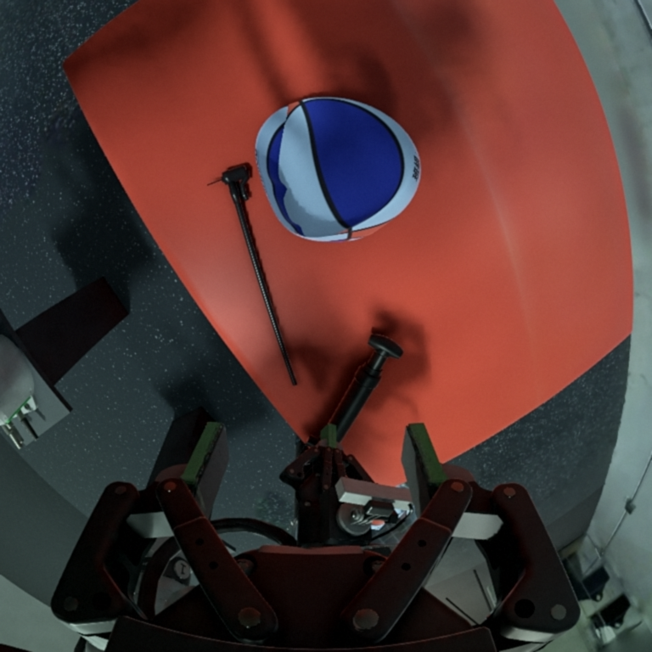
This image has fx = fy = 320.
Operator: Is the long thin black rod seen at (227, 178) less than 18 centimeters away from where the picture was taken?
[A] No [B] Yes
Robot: [A] No
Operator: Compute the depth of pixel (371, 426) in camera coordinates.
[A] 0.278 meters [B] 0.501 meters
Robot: [B] 0.501 meters
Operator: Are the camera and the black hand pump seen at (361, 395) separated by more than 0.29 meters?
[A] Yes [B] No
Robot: [A] Yes
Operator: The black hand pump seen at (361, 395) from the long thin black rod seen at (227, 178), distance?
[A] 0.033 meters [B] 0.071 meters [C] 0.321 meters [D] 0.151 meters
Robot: [C] 0.321 meters
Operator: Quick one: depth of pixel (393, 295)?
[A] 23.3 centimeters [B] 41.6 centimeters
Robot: [B] 41.6 centimeters
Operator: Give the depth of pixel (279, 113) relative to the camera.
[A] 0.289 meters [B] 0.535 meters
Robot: [A] 0.289 meters
